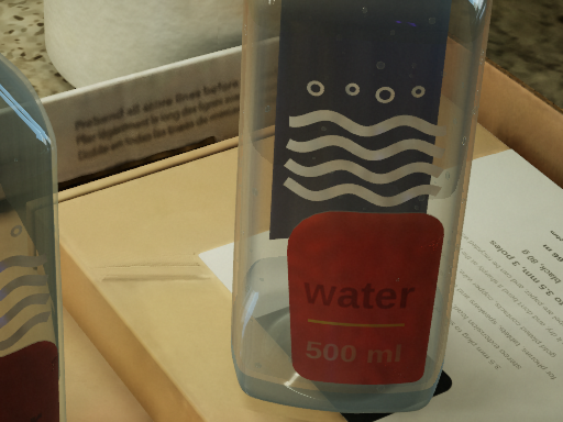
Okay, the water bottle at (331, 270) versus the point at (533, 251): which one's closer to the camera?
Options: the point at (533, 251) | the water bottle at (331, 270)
the water bottle at (331, 270)

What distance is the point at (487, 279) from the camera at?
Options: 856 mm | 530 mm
530 mm

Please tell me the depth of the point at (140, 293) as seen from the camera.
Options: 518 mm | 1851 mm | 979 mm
518 mm

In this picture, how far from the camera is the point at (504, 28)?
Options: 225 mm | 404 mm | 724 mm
724 mm

